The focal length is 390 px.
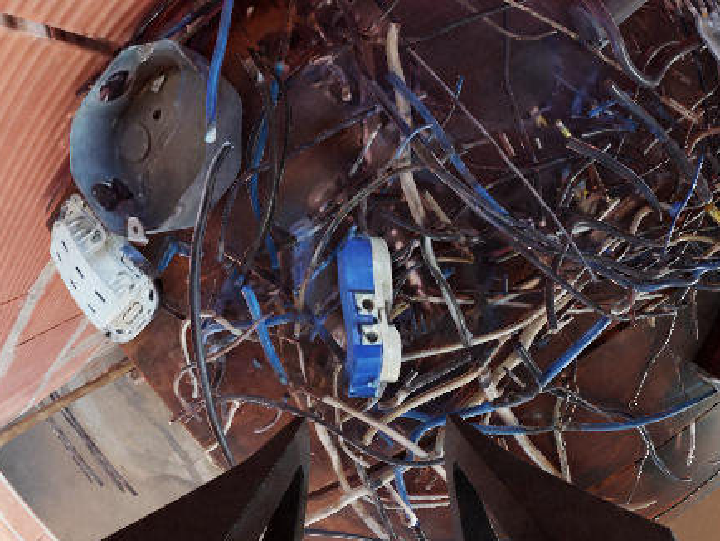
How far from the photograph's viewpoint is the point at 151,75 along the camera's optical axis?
0.605ft

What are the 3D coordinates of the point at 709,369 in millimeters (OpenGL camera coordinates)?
(203, -52, -156)

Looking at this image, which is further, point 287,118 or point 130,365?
point 130,365

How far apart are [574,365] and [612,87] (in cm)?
14.4

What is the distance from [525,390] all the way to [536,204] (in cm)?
9.0

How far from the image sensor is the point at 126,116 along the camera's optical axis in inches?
7.58

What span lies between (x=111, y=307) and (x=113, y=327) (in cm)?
3.4

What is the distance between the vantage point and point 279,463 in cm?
7.3

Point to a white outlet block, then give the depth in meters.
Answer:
(87,253), 0.185 meters

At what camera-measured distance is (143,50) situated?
150mm

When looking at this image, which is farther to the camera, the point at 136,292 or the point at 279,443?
the point at 136,292

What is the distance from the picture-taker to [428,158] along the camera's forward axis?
141mm

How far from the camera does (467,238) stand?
0.585 feet

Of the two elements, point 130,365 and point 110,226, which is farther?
point 130,365

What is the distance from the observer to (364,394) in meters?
0.167

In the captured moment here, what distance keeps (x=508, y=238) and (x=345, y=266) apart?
6.7 centimetres

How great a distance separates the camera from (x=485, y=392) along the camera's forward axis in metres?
0.192

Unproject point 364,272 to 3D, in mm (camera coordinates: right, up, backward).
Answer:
(2, -1, -164)
